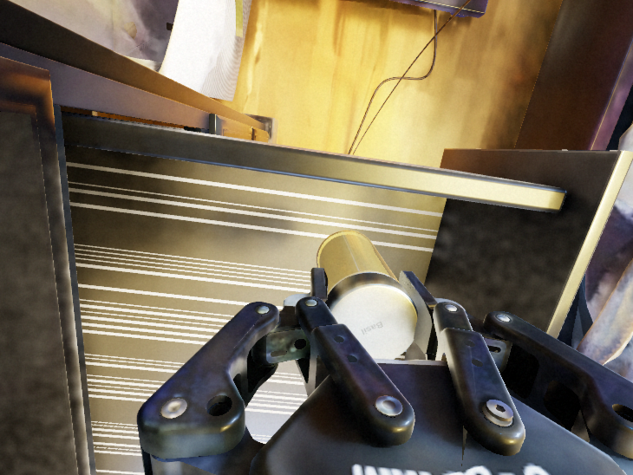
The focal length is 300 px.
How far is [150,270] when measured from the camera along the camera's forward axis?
0.322 metres

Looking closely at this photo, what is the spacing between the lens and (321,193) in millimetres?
302

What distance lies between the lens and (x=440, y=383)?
8.5cm

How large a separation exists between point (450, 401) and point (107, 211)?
1.108 feet

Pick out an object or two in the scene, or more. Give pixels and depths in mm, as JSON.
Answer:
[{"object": "container", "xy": [337, 253], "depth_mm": 176}]

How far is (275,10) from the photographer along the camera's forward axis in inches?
29.49

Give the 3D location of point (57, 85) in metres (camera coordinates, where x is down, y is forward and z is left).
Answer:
(-0.066, 0.133, 0.112)

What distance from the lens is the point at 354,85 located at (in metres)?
0.799

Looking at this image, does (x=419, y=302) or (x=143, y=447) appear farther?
(x=419, y=302)

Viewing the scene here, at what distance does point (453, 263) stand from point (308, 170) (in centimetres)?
18.6

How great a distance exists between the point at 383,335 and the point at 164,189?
25.7 cm

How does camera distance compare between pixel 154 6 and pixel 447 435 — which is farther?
pixel 154 6

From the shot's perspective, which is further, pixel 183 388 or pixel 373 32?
pixel 373 32

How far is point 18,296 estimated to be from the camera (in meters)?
0.111

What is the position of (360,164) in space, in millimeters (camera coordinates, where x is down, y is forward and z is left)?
(-38, 158, -23)

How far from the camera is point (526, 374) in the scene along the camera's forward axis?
113mm

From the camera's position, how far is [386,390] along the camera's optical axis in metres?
0.073

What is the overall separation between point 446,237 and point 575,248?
0.140 m
